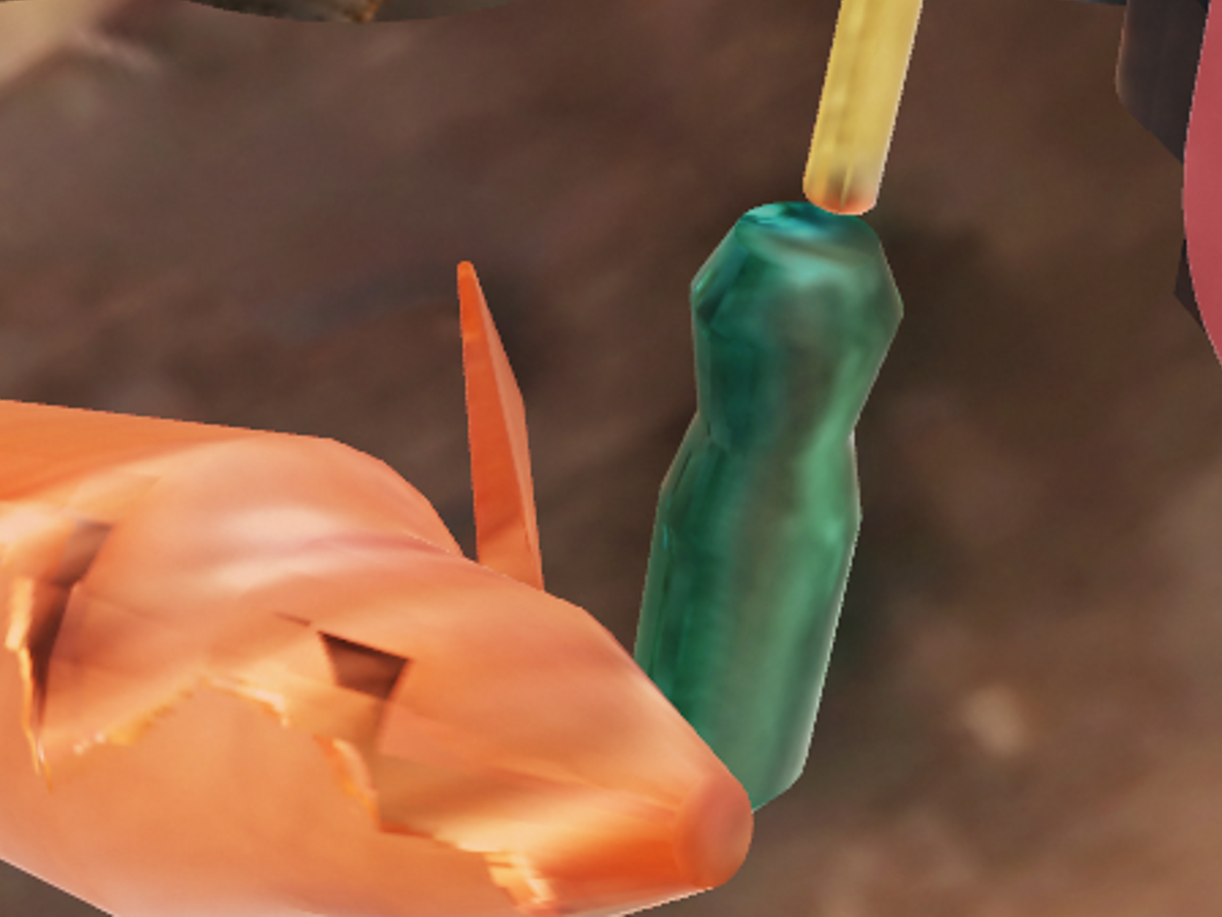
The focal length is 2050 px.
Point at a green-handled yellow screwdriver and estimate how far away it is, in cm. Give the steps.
Location: (747, 632)
Opposite edges: (694, 364), (867, 399)
Size in the image = √((867 − 694)² + (399 − 364)²) = 177 px
Real size ≈ 2.0 cm
Distance = focal length × real size ÷ size in the image = 2050 × 2.0 ÷ 177 = 23.2 cm
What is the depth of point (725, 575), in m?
0.238
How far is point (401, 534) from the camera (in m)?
0.179
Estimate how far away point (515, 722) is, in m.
0.150
